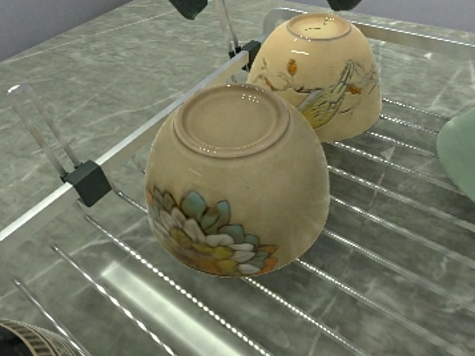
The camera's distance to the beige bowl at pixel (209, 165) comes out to 14.5 cm.
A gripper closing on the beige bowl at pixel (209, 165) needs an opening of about 9.6 cm.
